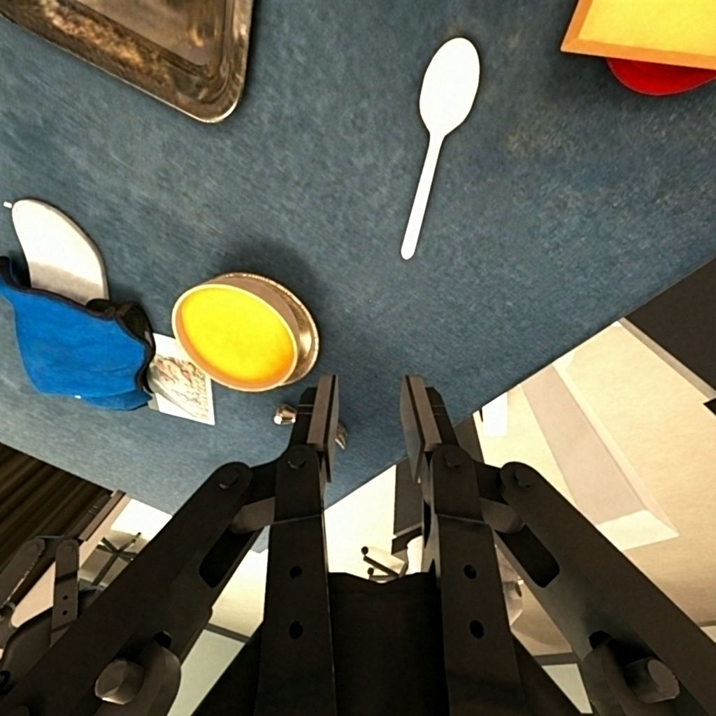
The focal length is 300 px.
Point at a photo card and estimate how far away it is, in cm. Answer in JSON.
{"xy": [182, 388], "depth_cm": 40.4}
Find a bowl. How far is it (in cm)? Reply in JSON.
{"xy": [247, 350], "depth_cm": 29.7}
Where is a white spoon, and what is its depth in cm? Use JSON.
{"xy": [461, 66], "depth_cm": 18.8}
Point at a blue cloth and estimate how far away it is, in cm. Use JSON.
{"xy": [102, 342], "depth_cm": 33.5}
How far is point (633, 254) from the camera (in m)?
0.242
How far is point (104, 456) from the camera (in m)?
0.541
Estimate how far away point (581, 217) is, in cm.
23.2
